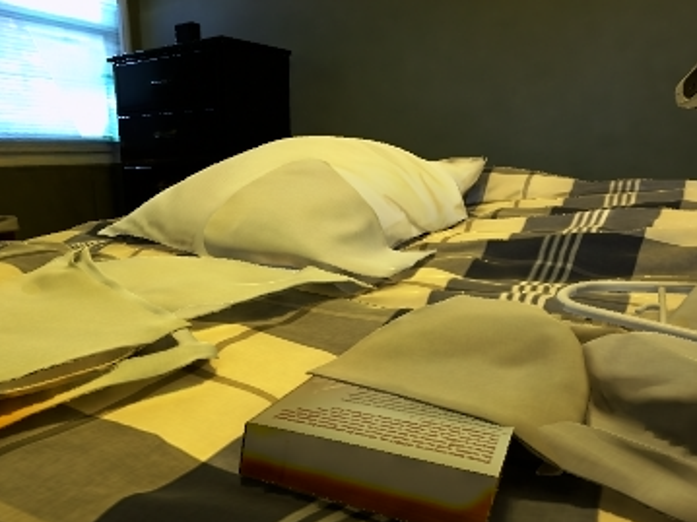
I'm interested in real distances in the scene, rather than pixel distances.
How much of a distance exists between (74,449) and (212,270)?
13.48 inches

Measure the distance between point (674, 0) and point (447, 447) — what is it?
7.397 ft

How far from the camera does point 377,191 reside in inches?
33.59

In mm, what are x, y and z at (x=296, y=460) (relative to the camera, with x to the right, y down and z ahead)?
(-23, 85, 239)

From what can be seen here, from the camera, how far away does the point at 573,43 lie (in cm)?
220.1

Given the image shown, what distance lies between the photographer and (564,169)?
7.449 ft

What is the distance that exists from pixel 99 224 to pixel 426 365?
29.63 inches

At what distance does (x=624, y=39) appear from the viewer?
213.1 centimetres

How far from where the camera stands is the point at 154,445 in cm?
26.5

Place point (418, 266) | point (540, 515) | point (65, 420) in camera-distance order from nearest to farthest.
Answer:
point (540, 515) < point (65, 420) < point (418, 266)

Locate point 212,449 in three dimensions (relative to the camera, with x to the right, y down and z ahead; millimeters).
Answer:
(-68, 93, 273)

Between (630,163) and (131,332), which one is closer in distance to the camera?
(131,332)

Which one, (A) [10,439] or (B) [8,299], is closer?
(A) [10,439]

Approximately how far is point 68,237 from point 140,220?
0.608 feet

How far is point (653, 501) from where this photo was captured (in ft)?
0.739

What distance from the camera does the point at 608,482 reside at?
235 millimetres

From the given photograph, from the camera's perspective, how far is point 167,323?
36.5 cm
